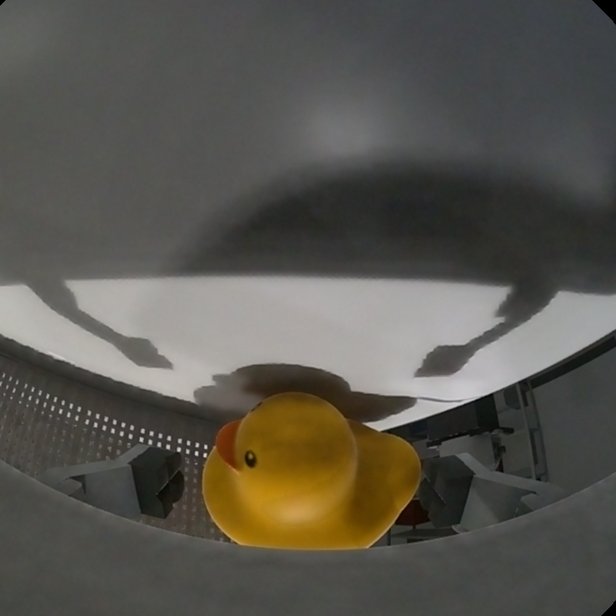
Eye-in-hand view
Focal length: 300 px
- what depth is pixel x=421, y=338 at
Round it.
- It's 7 cm away.
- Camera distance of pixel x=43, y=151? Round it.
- Somewhere near 3 cm.
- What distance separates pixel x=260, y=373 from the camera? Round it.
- 9 cm, roughly.
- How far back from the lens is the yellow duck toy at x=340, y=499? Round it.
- The depth is 9 cm.
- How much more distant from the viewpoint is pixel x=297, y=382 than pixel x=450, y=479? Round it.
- Approximately 3 cm.
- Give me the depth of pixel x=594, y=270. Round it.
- That's 5 cm.
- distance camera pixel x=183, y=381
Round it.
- About 10 cm from the camera.
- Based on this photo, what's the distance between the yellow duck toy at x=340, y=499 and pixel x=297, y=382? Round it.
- Roughly 4 cm.
